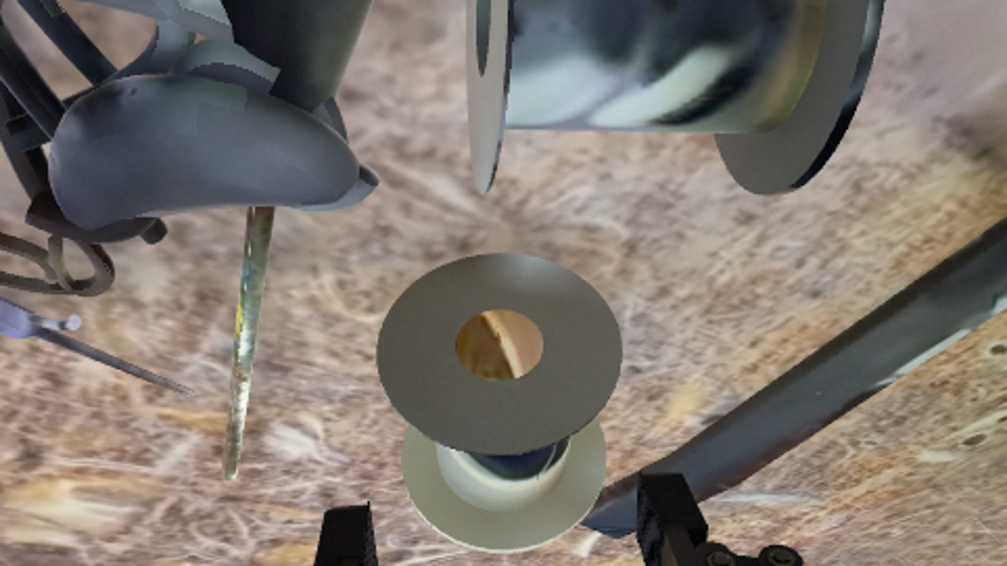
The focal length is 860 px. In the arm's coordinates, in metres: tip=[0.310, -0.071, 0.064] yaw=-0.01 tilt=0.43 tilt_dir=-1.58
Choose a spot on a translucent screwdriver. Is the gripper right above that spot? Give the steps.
Translucent screwdriver: at (13, 316)
Spot straight below the gripper: (498, 446)
Gap right in the image: about -0.104 m
Gap up in the image: about 0.014 m
Image right, in the arm's axes = (cos(yaw), sin(yaw)) = (cos(-0.01), sin(-0.01)) = (1.000, -0.010)
Image up, in the arm's axes = (-sin(yaw), cos(yaw)) = (0.010, 1.000)
Move = gap right * image right + gap up * image up = -0.104 * (1.000, -0.010) + 0.014 * (0.010, 1.000) = (-0.104, 0.015) m
Goal = tip + move = (0.310, -0.071) + (-0.104, 0.015) = (0.206, -0.056) m
Distance to move = sqrt((-0.104)^2 + 0.015^2) = 0.105 m
Lined up (within 0.02 m)? 0.105 >= 0.02, so no
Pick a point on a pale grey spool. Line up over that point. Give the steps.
Pale grey spool: at (535, 339)
Spot straight below the gripper: (498, 446)
Gap right in the image: about 0.010 m
Gap up in the image: about 0.009 m
Image right, in the arm's axes = (cos(yaw), sin(yaw)) = (cos(-0.01), sin(-0.01)) = (1.000, -0.010)
Image up, in the arm's axes = (-sin(yaw), cos(yaw)) = (0.010, 1.000)
Move = gap right * image right + gap up * image up = 0.010 * (1.000, -0.010) + 0.009 * (0.010, 1.000) = (0.010, 0.009) m
Goal = tip + move = (0.310, -0.071) + (0.010, 0.009) = (0.320, -0.062) m
Distance to move = sqrt(0.010^2 + 0.009^2) = 0.013 m
Already lined up (within 0.02 m)? 0.013 < 0.02, so yes
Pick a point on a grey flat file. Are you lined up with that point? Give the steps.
Grey flat file: at (801, 410)
Spot straight below the gripper: (498, 446)
Gap right in the image: about 0.095 m
Gap up in the image: about -0.063 m (measured in the arm's xy plane; from this camera angle, the point appears above the landing spot)
Image right, in the arm's axes = (cos(yaw), sin(yaw)) = (cos(-0.01), sin(-0.01)) = (1.000, -0.010)
Image up, in the arm's axes = (-sin(yaw), cos(yaw)) = (0.010, 1.000)
Move = gap right * image right + gap up * image up = 0.095 * (1.000, -0.010) + (-0.063) * (0.010, 1.000) = (0.094, -0.064) m
Goal = tip + move = (0.310, -0.071) + (0.094, -0.064) = (0.404, -0.135) m
Distance to move = sqrt(0.094^2 + (-0.064)^2) = 0.114 m
Lined up (within 0.02 m)? 0.114 >= 0.02, so no
